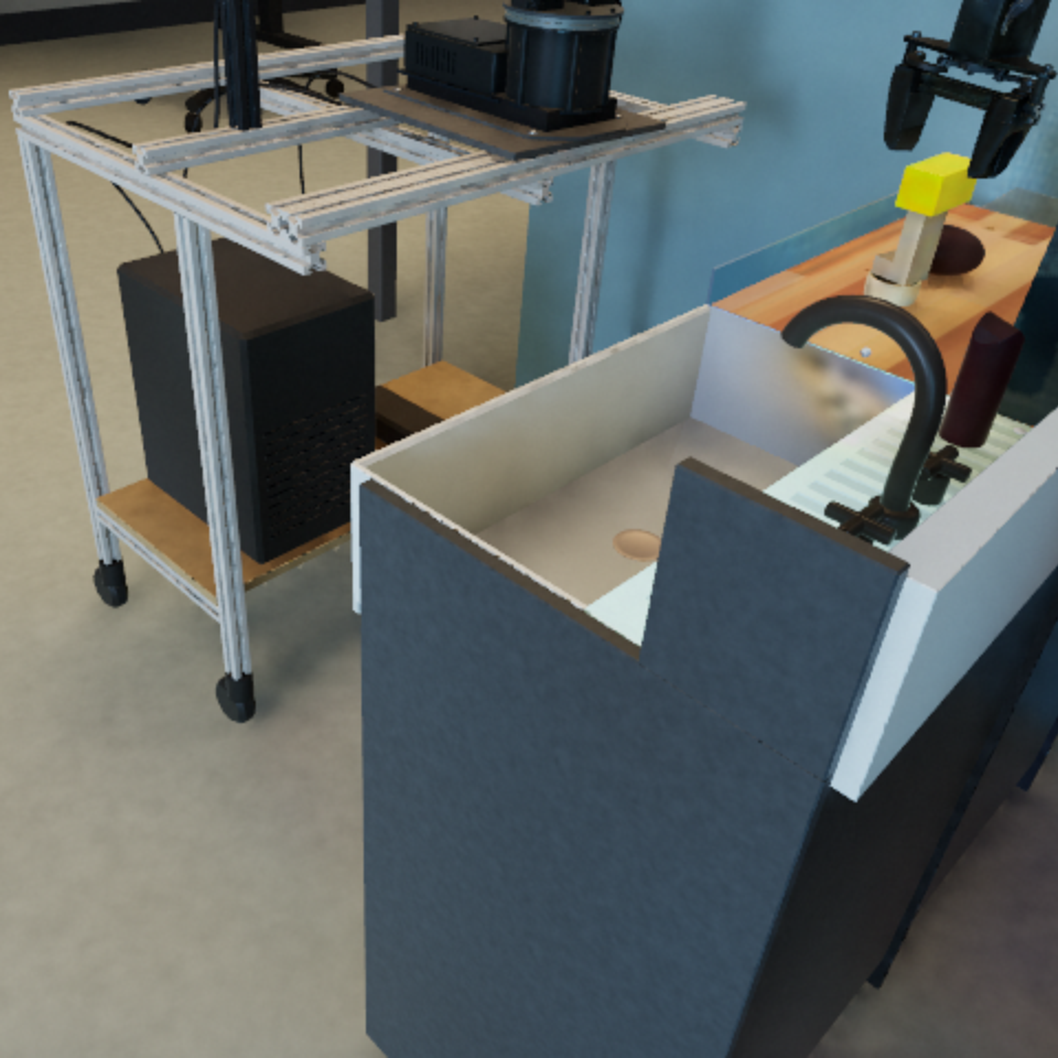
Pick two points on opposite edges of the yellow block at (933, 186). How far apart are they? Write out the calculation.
Physical span ≈ 3.7 cm
Edges: (924, 161), (942, 211)
Span in the image = sqrt((942 - 924)^2 + (211 - 161)^2) = 53 px
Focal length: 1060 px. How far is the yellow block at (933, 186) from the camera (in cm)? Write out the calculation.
Depth = focal length * physical span / span in the image = 1060 * 3.7 / 53 = 74.0 cm
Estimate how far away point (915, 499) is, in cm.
56.6
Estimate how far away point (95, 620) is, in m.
1.273
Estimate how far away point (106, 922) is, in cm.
94.3
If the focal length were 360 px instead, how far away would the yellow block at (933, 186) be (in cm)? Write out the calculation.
Depth = focal length * physical span / span in the image = 360 * 3.7 / 53 = 25.1 cm
